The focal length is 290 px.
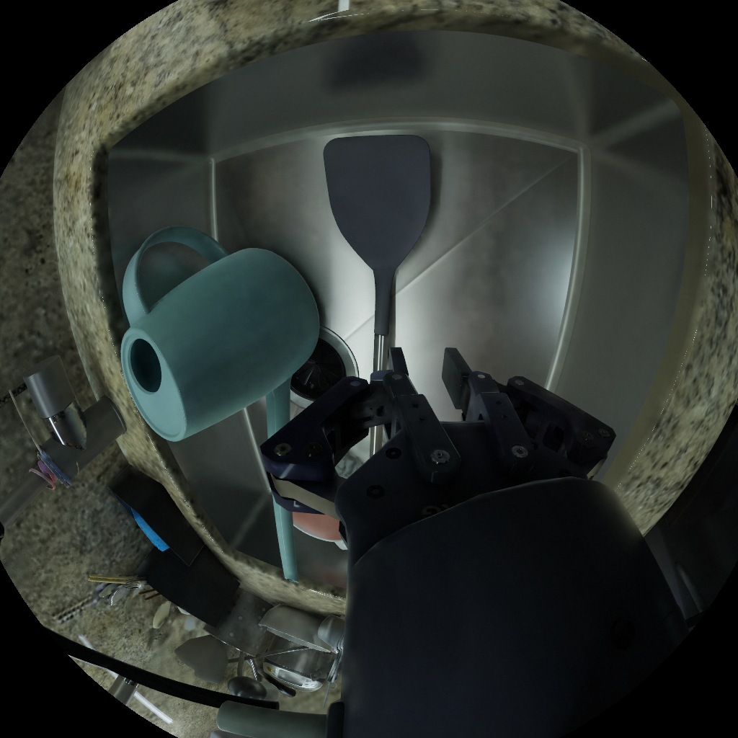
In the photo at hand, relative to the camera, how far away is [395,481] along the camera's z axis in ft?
0.250

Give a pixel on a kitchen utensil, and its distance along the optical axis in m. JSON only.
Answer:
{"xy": [211, 647], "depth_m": 0.284}

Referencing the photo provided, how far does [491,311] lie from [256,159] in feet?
0.926

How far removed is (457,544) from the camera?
0.036 m

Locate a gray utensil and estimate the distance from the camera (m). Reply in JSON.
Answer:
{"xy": [378, 185], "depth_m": 0.200}

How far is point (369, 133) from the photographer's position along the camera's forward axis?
195 millimetres

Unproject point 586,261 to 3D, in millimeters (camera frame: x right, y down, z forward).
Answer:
(191, -95, 188)

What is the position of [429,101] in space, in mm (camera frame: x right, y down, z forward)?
(45, -196, 142)

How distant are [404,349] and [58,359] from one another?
13.90 inches

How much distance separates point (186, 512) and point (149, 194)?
37.1 centimetres

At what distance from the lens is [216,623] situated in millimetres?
321

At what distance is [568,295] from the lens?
0.707 ft

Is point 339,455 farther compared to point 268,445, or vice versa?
point 339,455

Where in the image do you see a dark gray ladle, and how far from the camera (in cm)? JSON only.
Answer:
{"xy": [241, 654], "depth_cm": 30.5}

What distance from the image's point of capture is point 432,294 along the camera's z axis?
0.256m

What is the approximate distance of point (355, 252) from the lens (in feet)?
0.836

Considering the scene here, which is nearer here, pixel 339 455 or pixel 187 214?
pixel 339 455

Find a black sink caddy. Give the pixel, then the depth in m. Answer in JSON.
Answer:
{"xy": [208, 579], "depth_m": 0.327}

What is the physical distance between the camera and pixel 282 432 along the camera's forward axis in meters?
0.091

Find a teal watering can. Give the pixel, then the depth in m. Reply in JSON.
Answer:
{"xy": [179, 353], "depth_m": 0.149}

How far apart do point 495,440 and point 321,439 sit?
5.6 centimetres

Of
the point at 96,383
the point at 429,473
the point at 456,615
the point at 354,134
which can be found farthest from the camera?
the point at 96,383
